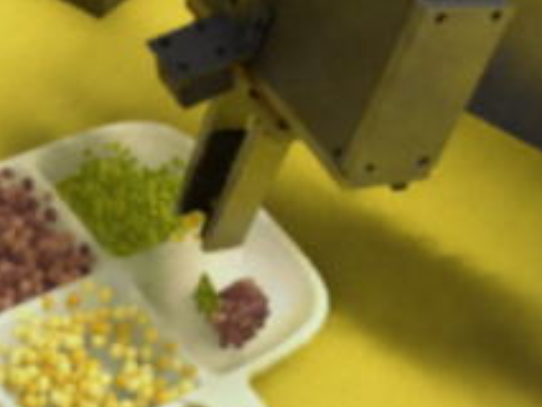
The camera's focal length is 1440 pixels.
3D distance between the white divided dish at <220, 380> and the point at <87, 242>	0.100 m
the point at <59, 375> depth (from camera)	0.628 m
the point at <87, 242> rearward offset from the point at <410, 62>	0.185 m
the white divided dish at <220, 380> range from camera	0.634 m
